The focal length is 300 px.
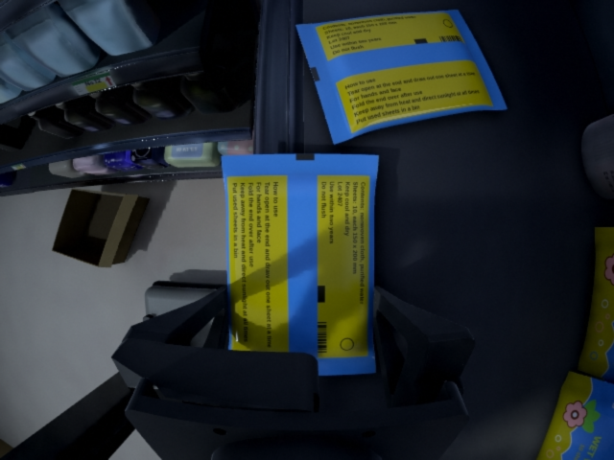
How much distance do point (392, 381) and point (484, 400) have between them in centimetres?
11.7

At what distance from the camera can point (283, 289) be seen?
160mm

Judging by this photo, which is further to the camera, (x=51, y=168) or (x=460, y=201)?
(x=51, y=168)

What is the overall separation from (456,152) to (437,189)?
0.095 ft

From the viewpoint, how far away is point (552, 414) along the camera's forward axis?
0.18 meters

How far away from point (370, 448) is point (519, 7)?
0.34 metres

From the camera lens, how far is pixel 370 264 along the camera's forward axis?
16.4 centimetres

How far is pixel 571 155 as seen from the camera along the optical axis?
176mm

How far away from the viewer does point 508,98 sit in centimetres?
17.7

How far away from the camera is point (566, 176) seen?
17.6cm

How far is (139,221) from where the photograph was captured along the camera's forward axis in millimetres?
1179

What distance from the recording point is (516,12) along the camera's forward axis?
0.578ft

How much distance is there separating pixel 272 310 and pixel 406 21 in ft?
0.67

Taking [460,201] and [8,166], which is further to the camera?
[8,166]

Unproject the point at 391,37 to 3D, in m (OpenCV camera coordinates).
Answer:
(0.055, -0.124, 0.164)

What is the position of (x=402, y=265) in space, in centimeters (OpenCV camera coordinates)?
(5.8, 2.2, 17.9)

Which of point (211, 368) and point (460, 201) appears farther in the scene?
point (460, 201)

